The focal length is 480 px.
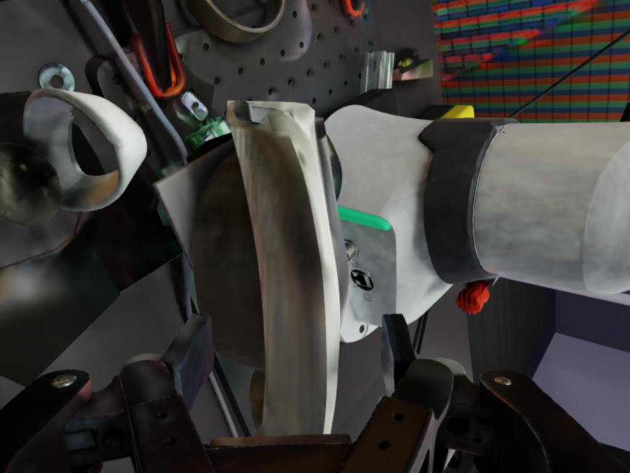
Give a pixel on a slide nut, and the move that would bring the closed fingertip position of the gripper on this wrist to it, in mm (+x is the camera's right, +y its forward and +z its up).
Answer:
[186,98], offset (-86, 169, 136)

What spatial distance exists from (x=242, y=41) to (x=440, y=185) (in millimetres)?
189

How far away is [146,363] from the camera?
0.133 meters

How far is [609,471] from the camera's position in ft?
0.303

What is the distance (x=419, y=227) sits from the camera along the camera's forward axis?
347 mm

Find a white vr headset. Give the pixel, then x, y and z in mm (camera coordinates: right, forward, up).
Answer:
(281, 204), at (-11, 156, 10)

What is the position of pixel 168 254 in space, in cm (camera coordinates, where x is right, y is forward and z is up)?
(-9.3, 30.7, -1.1)

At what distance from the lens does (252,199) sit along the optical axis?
17.0 cm

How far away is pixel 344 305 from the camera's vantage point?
0.212m

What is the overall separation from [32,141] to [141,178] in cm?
5.1

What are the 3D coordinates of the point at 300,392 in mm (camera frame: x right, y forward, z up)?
(-5, 170, -55)

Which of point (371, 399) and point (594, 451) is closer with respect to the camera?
point (594, 451)

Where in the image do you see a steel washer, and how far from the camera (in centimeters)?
(51, 69), 29.5 centimeters

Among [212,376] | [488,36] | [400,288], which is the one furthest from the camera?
[488,36]

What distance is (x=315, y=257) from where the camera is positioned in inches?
5.82

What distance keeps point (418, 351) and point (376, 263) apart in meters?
0.319

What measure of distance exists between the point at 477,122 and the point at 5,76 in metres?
0.301

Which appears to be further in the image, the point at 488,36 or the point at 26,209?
the point at 488,36

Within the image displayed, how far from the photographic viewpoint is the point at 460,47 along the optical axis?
1099 millimetres

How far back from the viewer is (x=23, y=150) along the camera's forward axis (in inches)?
8.33
